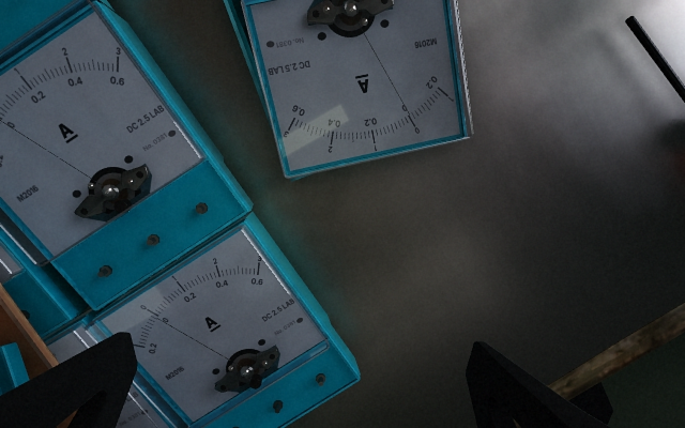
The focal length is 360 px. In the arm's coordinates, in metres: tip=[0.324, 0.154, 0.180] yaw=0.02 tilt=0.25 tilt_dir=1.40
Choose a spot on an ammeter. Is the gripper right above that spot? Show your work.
Ammeter: at (89, 163)
Where the gripper would land: (307, 244)
Offset right in the picture ~ -0.098 m
Offset up in the picture ~ 0.046 m
Picture right, in the arm's axes = (cos(yaw), sin(yaw)) = (cos(0.02), sin(0.02)) = (1.000, 0.020)
Picture up, in the arm's axes = (-sin(yaw), cos(yaw)) = (-0.020, 1.000)
Move = offset right * picture right + offset up * picture up = -0.098 * (1.000, 0.020) + 0.046 * (-0.020, 1.000) = (-0.099, 0.044) m
New position = tip + move = (0.324, 0.154) + (-0.099, 0.044) = (0.225, 0.198) m
Distance to move = sqrt((-0.099)**2 + 0.044**2) = 0.108 m
Lined up (within 0.02 m)? 0.108 >= 0.02, so no
